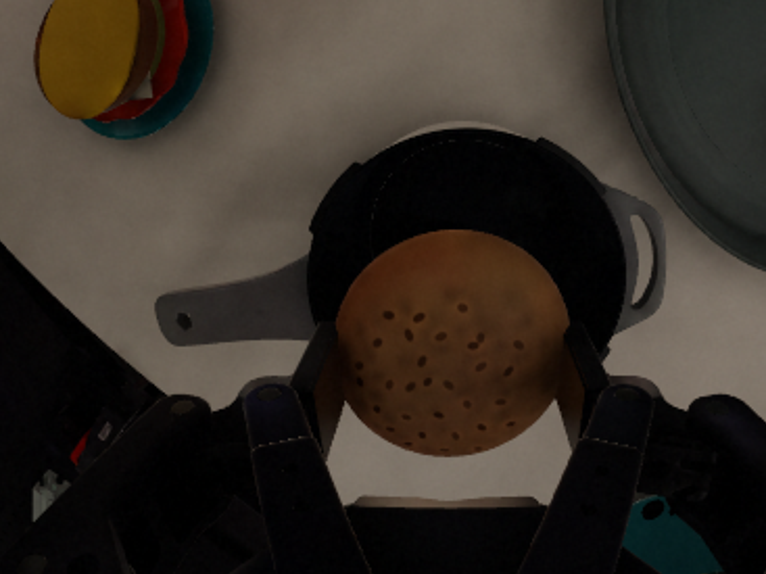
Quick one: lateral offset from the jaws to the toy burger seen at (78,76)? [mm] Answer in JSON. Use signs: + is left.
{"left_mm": 165}
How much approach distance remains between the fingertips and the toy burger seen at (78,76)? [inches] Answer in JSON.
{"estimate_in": 2.5}
